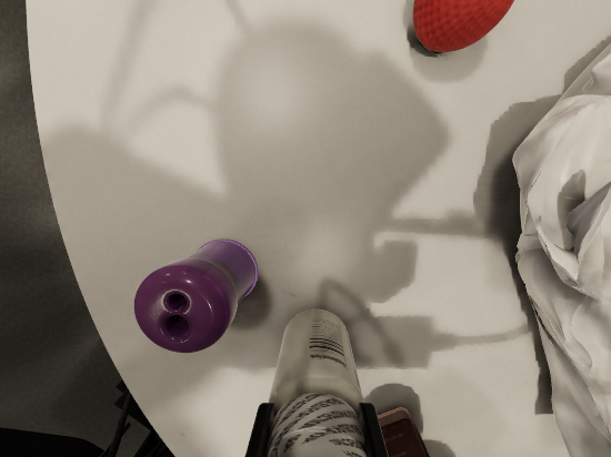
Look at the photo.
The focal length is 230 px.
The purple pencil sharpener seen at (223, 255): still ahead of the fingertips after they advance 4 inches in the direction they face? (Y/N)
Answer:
N
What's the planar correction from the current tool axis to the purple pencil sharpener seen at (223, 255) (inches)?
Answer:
2.1 inches to the left and 2.6 inches up
